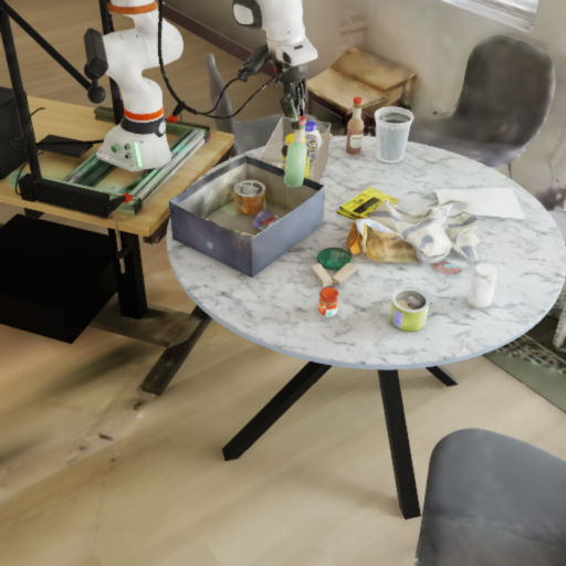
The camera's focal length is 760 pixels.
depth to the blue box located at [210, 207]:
206 cm
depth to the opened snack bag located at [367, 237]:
193 cm
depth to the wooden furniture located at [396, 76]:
368 cm
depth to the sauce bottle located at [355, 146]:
233 cm
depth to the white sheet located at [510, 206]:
211 cm
